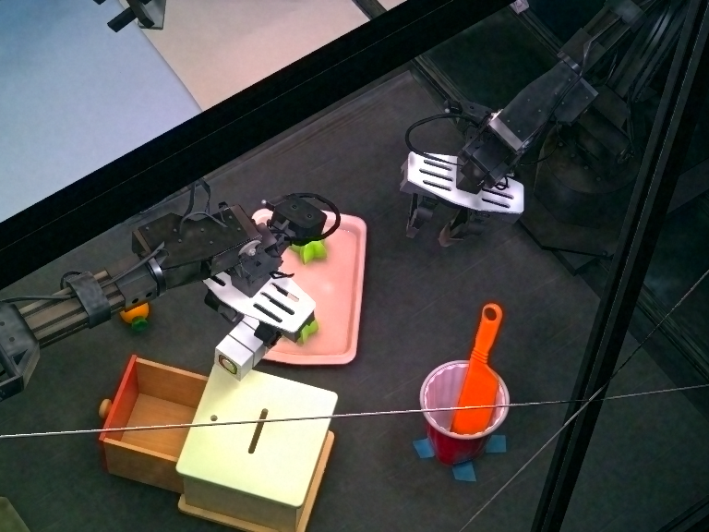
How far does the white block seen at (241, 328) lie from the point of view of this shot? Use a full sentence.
The white block seen at (241, 328) lies at roughly 6.7 ft from the camera.

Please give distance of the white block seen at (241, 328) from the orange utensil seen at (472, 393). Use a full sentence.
The distance from the white block seen at (241, 328) to the orange utensil seen at (472, 393) is 1.0 ft.

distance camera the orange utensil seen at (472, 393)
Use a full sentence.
The orange utensil seen at (472, 393) lies at roughly 7.1 ft from the camera.

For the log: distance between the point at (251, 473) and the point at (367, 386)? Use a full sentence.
From the point at (251, 473) to the point at (367, 386) it is 0.8 ft.

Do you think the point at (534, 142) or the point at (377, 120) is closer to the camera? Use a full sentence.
In the depth comparison of the point at (534, 142) and the point at (377, 120), the closer one is the point at (534, 142).

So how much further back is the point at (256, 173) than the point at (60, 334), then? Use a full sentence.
The depth gap between the point at (60, 334) and the farther point at (256, 173) is 2.1 ft.

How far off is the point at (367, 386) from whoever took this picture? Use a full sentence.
In camera coordinates, the point at (367, 386) has a depth of 7.4 ft.

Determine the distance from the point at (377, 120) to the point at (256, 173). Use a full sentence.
The distance of the point at (377, 120) from the point at (256, 173) is about 0.6 ft.

